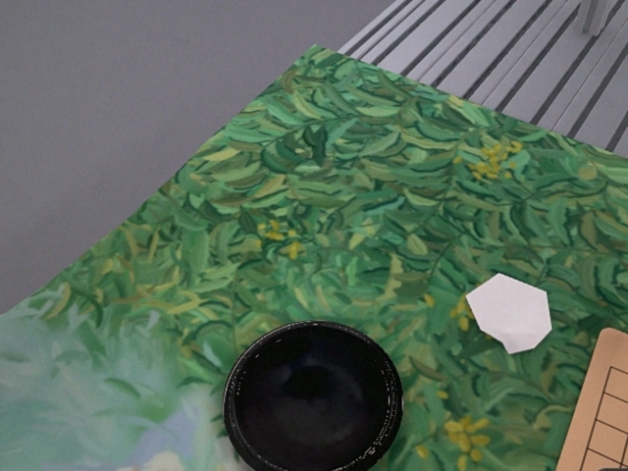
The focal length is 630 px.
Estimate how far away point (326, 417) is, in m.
0.450
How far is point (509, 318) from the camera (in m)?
0.500
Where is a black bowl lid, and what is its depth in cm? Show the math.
Position in the image: (335, 375)
Edge pixels: (222, 395), (404, 395)
Size in pixels = 404 - 222 = 182 px
True size ≈ 13.0 cm
Distance from the camera = focal length * true size / size in pixels = 630 * 13.0 / 182 = 45.0 cm
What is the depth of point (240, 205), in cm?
59.5
